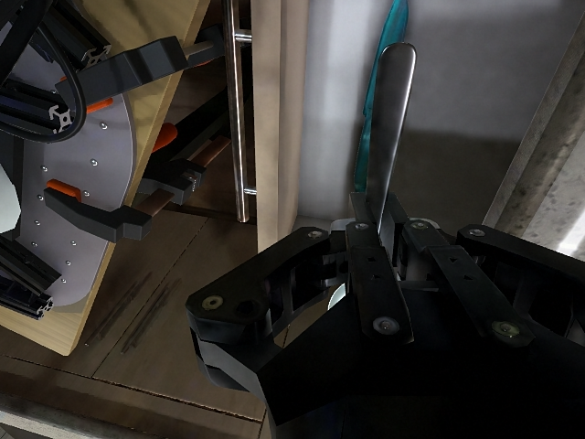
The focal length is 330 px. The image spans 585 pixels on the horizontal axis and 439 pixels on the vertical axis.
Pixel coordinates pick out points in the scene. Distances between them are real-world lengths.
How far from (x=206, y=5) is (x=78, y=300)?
0.380 meters

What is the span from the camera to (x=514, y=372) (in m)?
0.069

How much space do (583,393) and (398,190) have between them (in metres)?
0.281

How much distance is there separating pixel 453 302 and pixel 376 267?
2.1 centimetres

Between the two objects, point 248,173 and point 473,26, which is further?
point 248,173

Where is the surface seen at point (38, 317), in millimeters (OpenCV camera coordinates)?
(-317, 123, 411)

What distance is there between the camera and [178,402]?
71.4 cm

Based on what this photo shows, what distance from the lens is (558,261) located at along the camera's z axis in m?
0.099

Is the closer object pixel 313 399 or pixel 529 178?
pixel 313 399

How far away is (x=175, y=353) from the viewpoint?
31.73 inches

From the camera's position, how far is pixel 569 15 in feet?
0.751

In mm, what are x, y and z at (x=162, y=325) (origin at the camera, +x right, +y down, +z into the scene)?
(-345, 280, 869)

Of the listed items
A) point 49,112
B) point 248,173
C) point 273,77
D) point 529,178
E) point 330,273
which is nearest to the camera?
point 330,273

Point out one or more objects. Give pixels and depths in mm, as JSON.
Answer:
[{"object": "metal utensil", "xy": [396, 96], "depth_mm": 121}]

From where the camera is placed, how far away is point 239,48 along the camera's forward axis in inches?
9.71

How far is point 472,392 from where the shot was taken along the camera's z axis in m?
0.066

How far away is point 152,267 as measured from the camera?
103.6 cm

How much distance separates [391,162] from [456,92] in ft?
0.594
